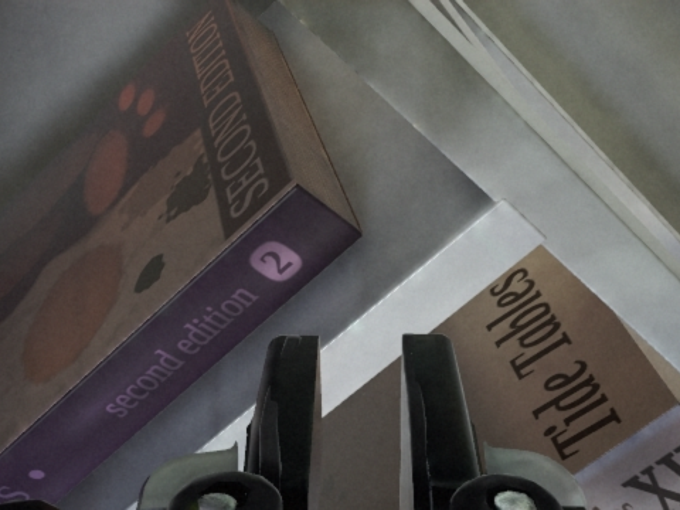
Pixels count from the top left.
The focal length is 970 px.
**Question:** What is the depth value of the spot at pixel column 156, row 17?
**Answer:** roughly 37.6 cm

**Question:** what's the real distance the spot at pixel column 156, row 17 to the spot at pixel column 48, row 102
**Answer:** roughly 5.9 cm

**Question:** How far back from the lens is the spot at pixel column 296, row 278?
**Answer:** roughly 23.4 cm

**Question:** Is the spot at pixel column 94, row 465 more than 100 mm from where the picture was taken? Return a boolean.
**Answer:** true

